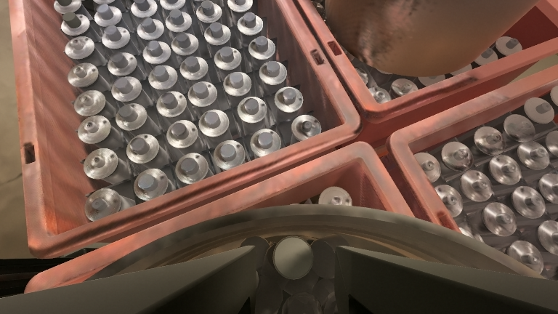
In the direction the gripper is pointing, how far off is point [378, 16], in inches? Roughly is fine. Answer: 8 in.
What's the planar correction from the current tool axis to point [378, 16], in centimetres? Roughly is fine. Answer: 9 cm right and 14 cm up.
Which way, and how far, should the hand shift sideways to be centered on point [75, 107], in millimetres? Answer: 228 mm left.
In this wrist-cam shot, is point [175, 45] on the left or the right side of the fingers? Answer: Left.
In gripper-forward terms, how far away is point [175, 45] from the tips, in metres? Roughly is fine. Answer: 0.26 m.
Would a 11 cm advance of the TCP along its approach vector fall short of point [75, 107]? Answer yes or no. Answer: Yes.
